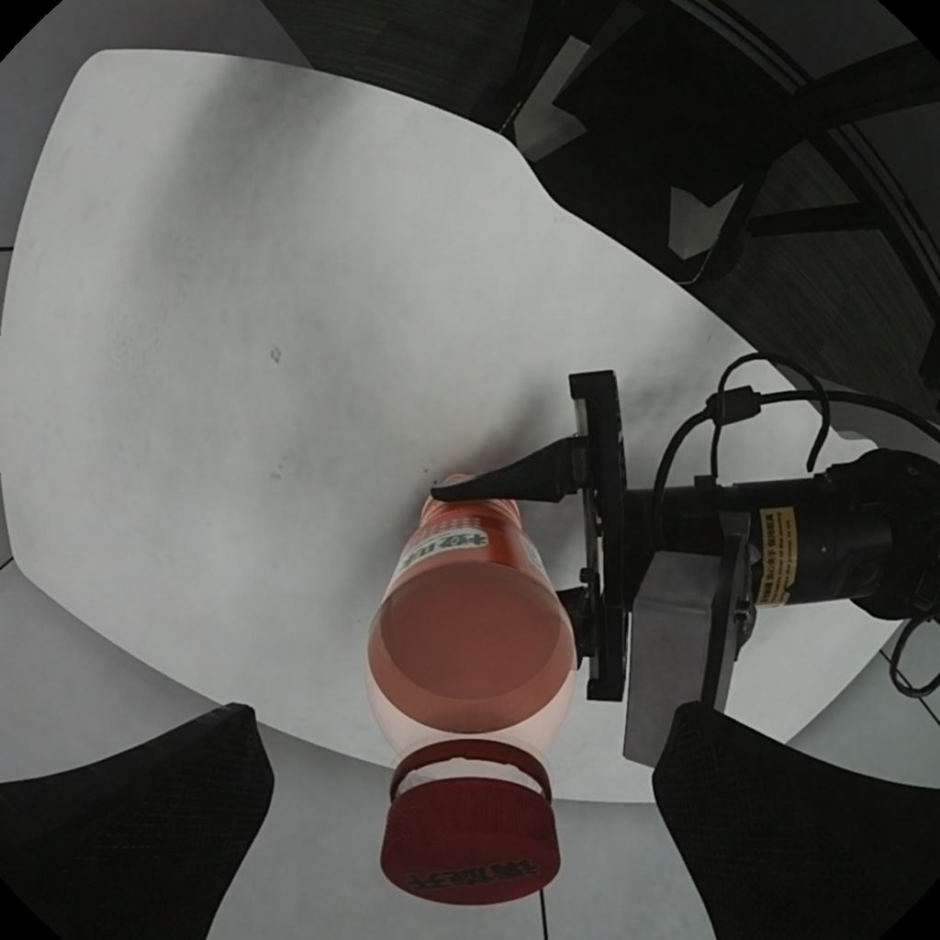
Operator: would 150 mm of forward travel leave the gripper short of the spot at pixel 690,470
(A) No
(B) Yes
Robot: (B) Yes
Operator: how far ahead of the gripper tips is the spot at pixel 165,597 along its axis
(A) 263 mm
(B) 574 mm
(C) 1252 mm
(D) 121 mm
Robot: (A) 263 mm
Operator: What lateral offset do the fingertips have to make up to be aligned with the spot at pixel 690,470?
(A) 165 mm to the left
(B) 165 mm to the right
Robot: (B) 165 mm to the right
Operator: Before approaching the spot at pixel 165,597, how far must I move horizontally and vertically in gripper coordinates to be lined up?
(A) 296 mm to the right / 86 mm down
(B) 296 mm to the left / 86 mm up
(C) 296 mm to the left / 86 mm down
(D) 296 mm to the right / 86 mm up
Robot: (C) 296 mm to the left / 86 mm down
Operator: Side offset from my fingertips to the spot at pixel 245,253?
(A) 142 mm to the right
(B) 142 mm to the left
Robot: (B) 142 mm to the left
